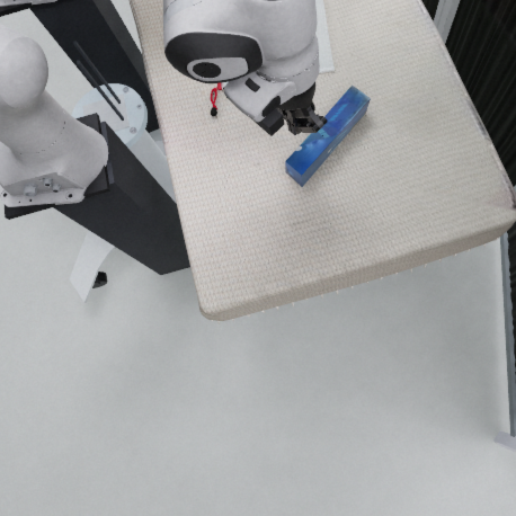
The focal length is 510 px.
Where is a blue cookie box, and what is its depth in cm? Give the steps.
Pixel: (355, 105)
Opposite edges: (290, 177), (363, 93)
Span in pixels = √((363 − 290)² + (177 − 93)²) = 111 px
True span ≈ 20.2 cm
Depth = focal length × true span ÷ span in pixels = 510 × 20.2 ÷ 111 = 92.8 cm
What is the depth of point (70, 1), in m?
1.180
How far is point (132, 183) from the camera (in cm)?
109.6
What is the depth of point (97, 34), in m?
1.295
